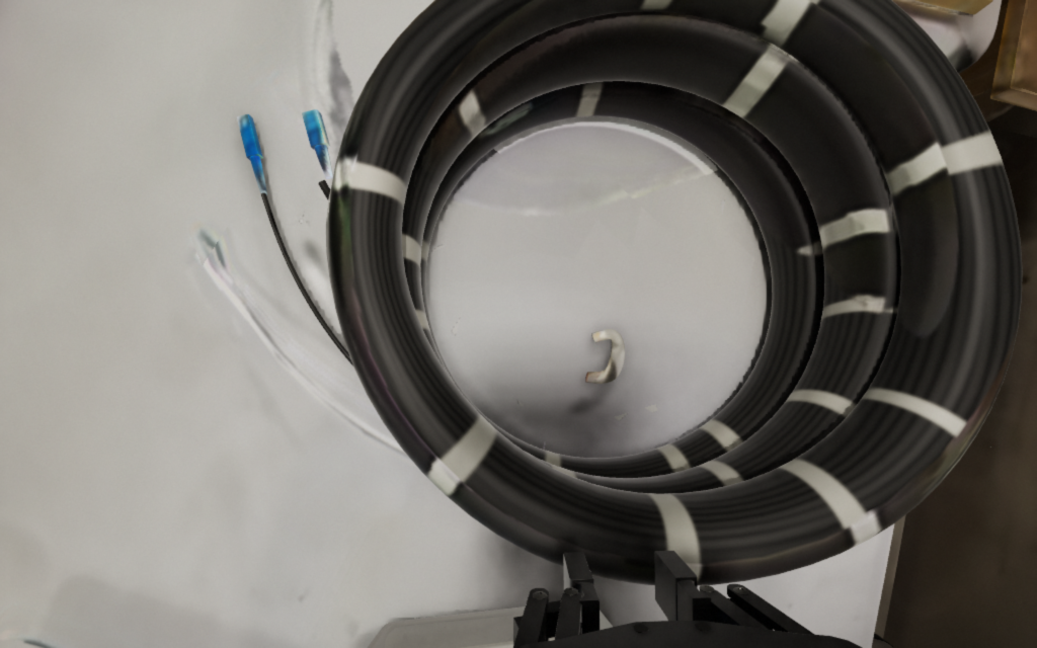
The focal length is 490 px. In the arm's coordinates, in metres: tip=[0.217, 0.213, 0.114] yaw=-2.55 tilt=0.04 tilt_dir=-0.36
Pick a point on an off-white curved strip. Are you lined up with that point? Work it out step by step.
Off-white curved strip: at (617, 337)
Where the gripper would land: (606, 549)
Error right in the image ~ 0.034 m
Error up in the image ~ 0.094 m
Image right, in the arm's axes = (cos(yaw), sin(yaw)) = (cos(-2.55), sin(-2.55)) = (-0.830, -0.558)
Image up, in the arm's axes = (-sin(yaw), cos(yaw)) = (0.558, -0.830)
Move = error right * image right + error up * image up = 0.034 * (-0.830, -0.558) + 0.094 * (0.558, -0.830) = (0.024, -0.097) m
Goal = tip + move = (0.217, 0.213) + (0.024, -0.097) = (0.241, 0.116) m
Distance to move = sqrt(0.024**2 + (-0.097)**2) = 0.100 m
Lined up (within 0.02 m)? 0.100 >= 0.02, so no
